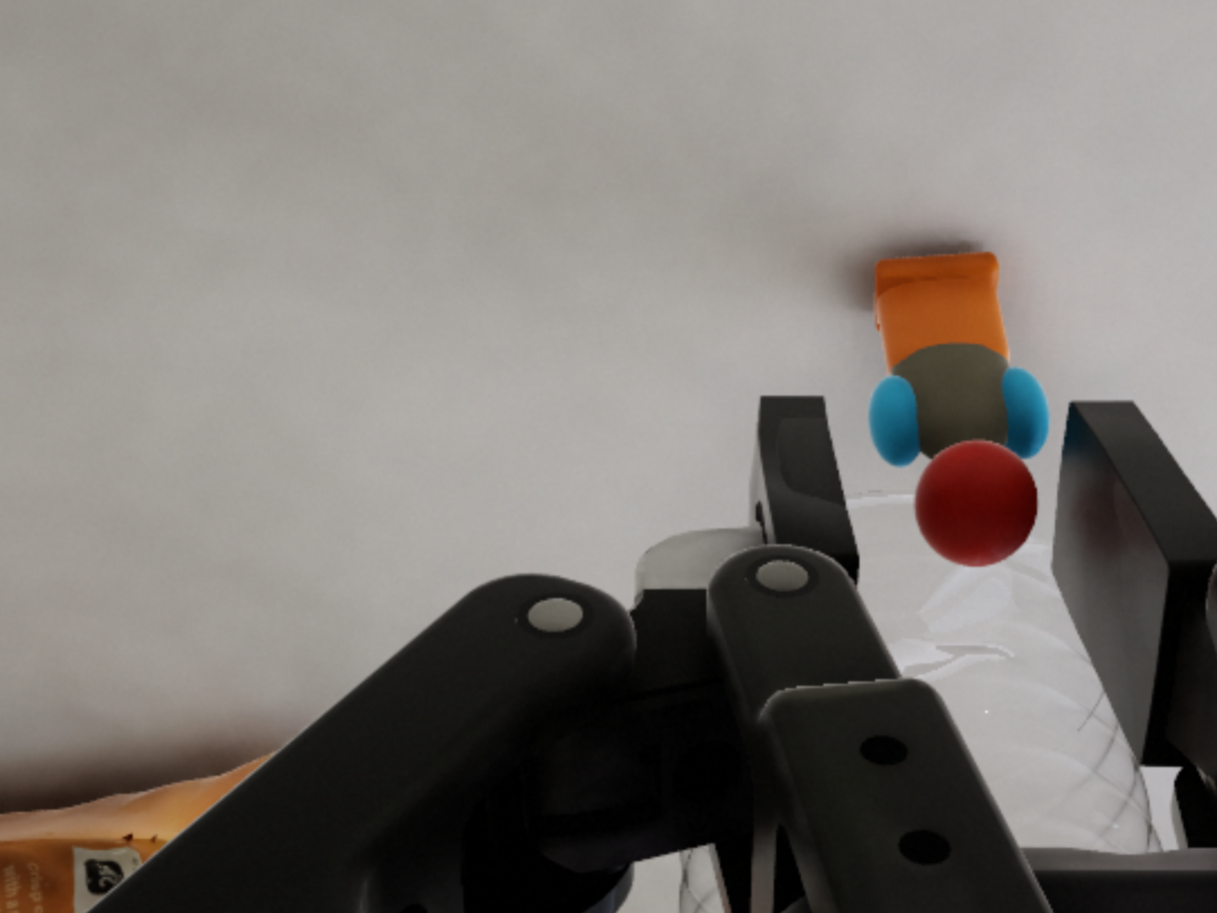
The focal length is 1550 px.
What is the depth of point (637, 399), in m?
0.21
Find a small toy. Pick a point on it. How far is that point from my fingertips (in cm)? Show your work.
Where the fingertips would meet: pixel (936, 476), depth ≈ 17.1 cm
Small toy: pixel (977, 525), depth ≈ 16.0 cm
Forward = object depth - fingertip depth = 16.0 - 17.1 = -1.1 cm
Right of the fingertips ≈ 0.3 cm
Down from the fingertips ≈ 0.5 cm
Distance = √(forward² + right² + down²) = √((-1.1)² + 0.3² + 0.5²) = 1.2 cm
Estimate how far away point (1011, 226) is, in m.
0.19
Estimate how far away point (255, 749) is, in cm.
25.9
